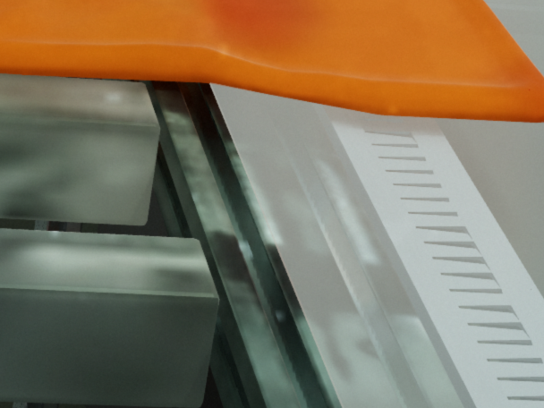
[request] I'm trying to figure out if the point at column 51, row 224 or the point at column 21, row 7 is closer to the camera. Which? Use a full sentence.
[reply] Out of the point at column 51, row 224 and the point at column 21, row 7, closest to the camera is the point at column 21, row 7.
[request] Estimate the distance from the camera to the point at column 179, row 125. Use a full sentence.
[reply] The depth of the point at column 179, row 125 is 0.796 meters.
[request] Estimate how far the point at column 21, row 7 lies from the point at column 269, row 46 in the physical scene. Use a full sentence.
[reply] Between the point at column 269, row 46 and the point at column 21, row 7, the distance is 0.095 meters.
[request] Given 1 meter, is the point at column 312, row 46 nearer the camera than that?
[reply] yes
[request] distance camera the point at column 269, row 46
Use a full sentence.
[reply] The point at column 269, row 46 has a depth from the camera of 0.853 meters.
[request] How far back from the lens is the point at column 344, row 22? Use a full sentence.
[reply] From the look of it, the point at column 344, row 22 is 0.885 meters from the camera.
[request] Work out how far the point at column 485, row 47 is from the camera's viewpoint. Use a full sentence.
[reply] The scene depth at the point at column 485, row 47 is 0.880 meters.
[request] distance the point at column 179, row 125 and the point at column 312, row 46
Use a full sentence.
[reply] The point at column 312, row 46 lies at a distance from the point at column 179, row 125 of about 0.084 meters.
